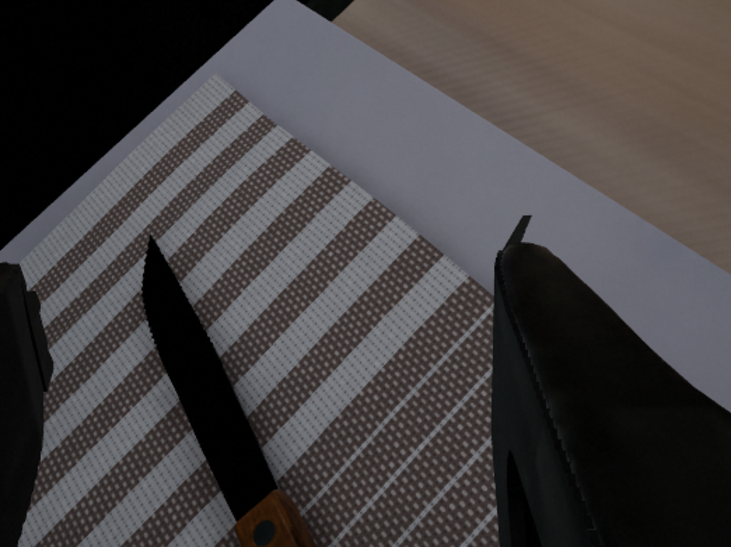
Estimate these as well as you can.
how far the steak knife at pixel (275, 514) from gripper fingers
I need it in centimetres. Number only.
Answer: 16.3
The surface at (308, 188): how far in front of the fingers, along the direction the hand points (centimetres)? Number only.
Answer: 19.6
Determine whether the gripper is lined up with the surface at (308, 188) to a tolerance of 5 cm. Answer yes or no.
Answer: no
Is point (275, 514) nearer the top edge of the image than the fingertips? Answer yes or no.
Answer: no
